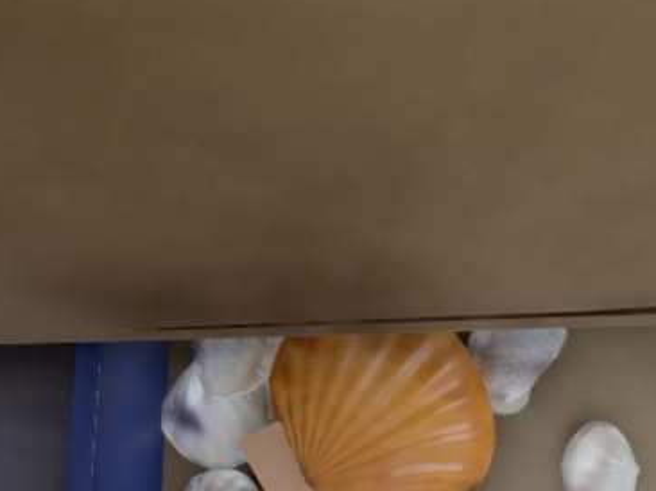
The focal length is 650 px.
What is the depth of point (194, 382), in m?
0.170
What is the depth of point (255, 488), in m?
0.173
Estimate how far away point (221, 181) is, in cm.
8.1
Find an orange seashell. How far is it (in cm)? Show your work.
Location: (355, 443)
Edges: (238, 445), (494, 437)
Size in the image = sqrt((494 - 238)**2 + (445 - 437)**2) = 256 px
Actual size ~ 6.6 cm
Depth = focal length * actual size / size in the image = 650 * 6.6 / 256 = 16.8 cm
